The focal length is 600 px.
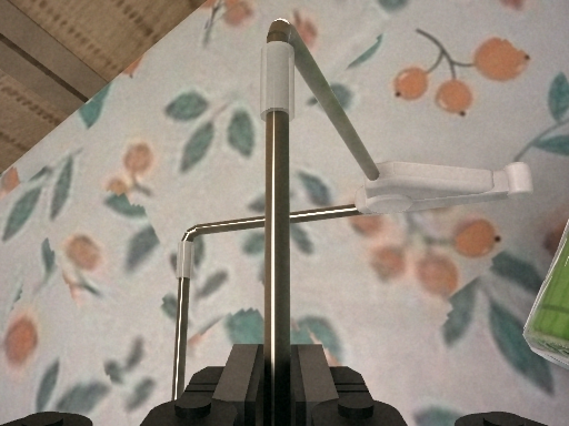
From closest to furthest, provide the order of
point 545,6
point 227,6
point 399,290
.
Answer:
point 399,290 → point 545,6 → point 227,6

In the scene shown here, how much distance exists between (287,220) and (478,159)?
9.17 inches

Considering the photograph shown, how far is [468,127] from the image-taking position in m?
0.34

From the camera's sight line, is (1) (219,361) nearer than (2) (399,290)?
No

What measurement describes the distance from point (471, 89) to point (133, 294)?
0.791 ft

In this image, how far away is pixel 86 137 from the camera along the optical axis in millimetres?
444

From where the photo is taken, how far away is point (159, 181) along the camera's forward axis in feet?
1.32

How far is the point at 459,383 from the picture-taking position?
0.965ft

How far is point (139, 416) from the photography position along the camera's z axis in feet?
1.16

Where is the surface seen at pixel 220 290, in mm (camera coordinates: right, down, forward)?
(-39, 47, 361)

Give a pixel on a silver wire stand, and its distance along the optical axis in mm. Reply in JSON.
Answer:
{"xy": [458, 185], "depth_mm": 230}

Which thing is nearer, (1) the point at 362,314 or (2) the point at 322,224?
(1) the point at 362,314

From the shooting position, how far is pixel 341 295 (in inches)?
13.06

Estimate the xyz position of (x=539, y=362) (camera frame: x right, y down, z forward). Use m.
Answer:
(0.121, 0.071, 0.284)

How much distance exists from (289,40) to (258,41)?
0.28m

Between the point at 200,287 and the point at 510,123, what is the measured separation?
20.3 cm

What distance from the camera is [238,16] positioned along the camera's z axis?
0.43 metres

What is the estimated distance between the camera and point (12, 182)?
455mm
